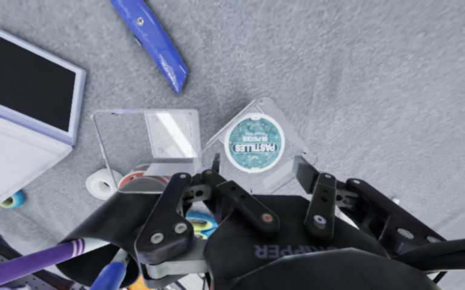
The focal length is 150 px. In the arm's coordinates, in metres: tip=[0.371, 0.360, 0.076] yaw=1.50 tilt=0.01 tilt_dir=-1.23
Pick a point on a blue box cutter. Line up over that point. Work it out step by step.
Blue box cutter: pixel (132, 9)
Going straight down, the gripper lands at: (253, 150)
Error right in the picture ≈ -0.147 m
Error up in the picture ≈ 0.149 m
Picture right, in the arm's axes = (cos(yaw), sin(yaw)) = (cos(1.50), sin(1.50)) = (0.071, 0.997)
Picture up, in the arm's axes = (-sin(yaw), cos(yaw)) = (-0.997, 0.071)
Move = error right × picture right + error up × picture up = -0.147 × (0.071, 0.997) + 0.149 × (-0.997, 0.071) = (-0.159, -0.136) m
Target = tip + move = (0.371, 0.360) + (-0.159, -0.136) = (0.212, 0.224) m
Length of the move = √((-0.159)² + (-0.136)²) = 0.209 m
Lined up to begin with (within 0.02 m)? 0.209 ≥ 0.02, so no
